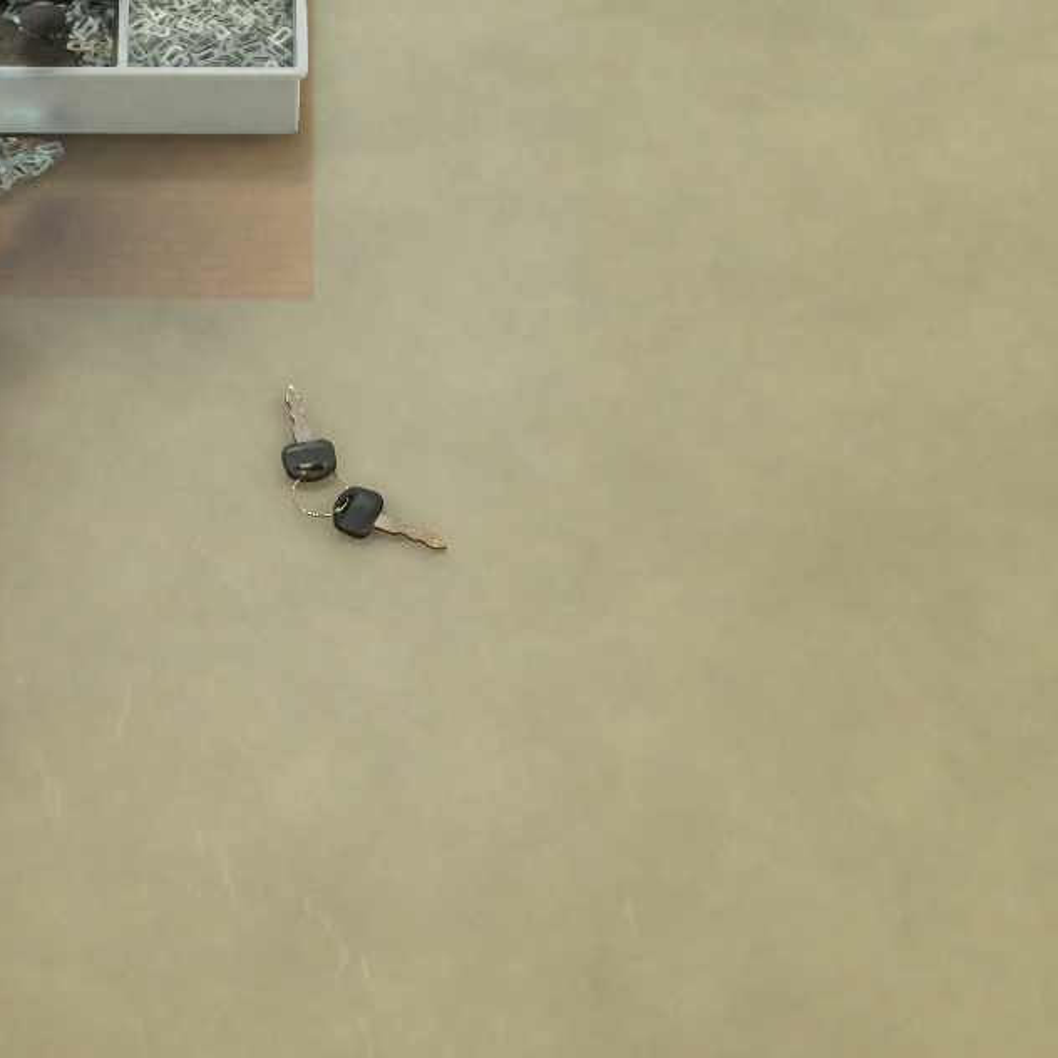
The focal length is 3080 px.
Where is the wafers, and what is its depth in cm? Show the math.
Pixel: (179, 42)
Edge pixels: (150, 33), (259, 33)
Apparent size = 259 - 150 = 109 px
Actual size: about 4.7 cm
Depth = focal length * actual size / apparent size = 3080 * 4.7 / 109 = 132.8 cm
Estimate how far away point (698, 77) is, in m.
1.360
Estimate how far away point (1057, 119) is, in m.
1.356
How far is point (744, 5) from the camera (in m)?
1.383
